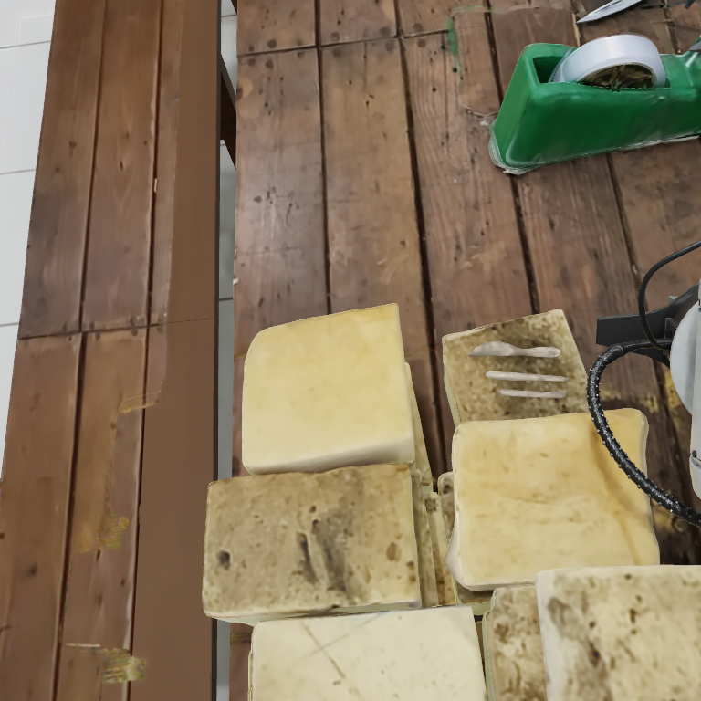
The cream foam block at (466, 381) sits 59.5 cm from the camera.
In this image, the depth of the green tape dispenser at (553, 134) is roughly 73.9 cm.
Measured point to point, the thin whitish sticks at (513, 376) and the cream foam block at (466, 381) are 3.5 cm apart.
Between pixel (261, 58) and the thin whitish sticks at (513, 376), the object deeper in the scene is pixel (261, 58).
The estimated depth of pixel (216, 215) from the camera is 117.6 cm.
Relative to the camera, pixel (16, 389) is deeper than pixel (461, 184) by 30.8 cm.
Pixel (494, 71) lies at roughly 83.4 cm from the camera.
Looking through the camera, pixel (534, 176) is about 77.6 cm away.
